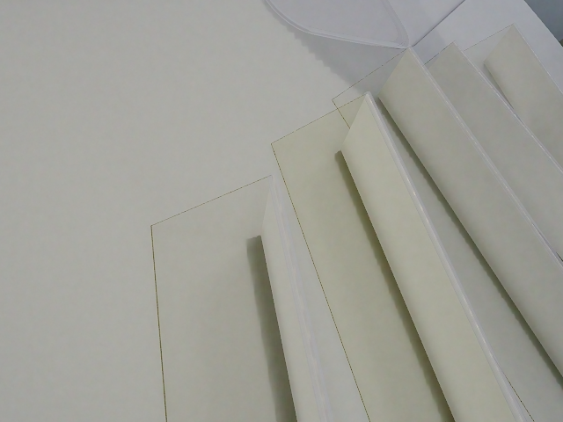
Query: Which one is less deep in the scene, pixel (62, 250) or pixel (327, 63)?
Result: pixel (62, 250)
Query: Report the point-to-point distance between pixel (150, 285) and pixel (12, 99).
Result: 0.076 m
Query: Work out how far pixel (186, 37) is from the camera's viewpoint.
Result: 0.206 m
Query: If I drew a straight line from pixel (186, 37) to pixel (106, 312), how long would it be?
Result: 0.134 m
Query: Please tell me the depth of pixel (106, 312) as seen from the camera.
Result: 0.130 m
